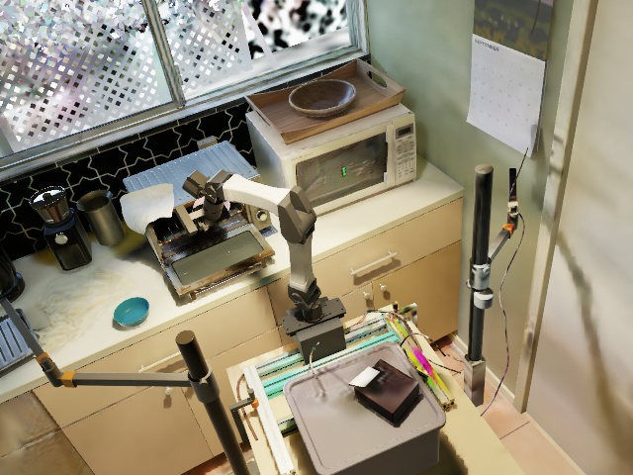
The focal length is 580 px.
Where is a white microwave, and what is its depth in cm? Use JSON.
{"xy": [385, 138], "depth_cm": 207.2}
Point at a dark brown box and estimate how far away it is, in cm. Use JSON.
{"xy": [383, 393], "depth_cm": 143.0}
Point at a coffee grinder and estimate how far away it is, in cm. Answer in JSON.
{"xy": [62, 235], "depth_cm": 200.7}
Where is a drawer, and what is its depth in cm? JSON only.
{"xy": [353, 274], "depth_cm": 211.3}
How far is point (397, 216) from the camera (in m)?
2.12
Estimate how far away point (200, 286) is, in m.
1.86
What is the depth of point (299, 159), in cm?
197.0
